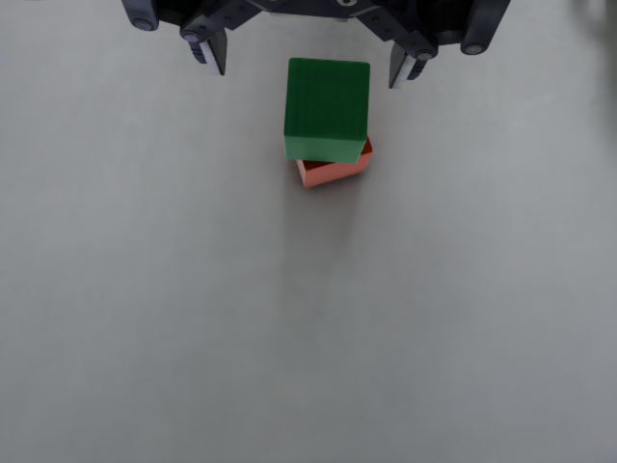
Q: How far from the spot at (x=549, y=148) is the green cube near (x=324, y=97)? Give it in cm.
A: 21.3
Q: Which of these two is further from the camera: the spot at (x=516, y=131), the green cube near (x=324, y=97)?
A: spot at (x=516, y=131)
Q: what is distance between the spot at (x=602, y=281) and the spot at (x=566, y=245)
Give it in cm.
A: 3.8
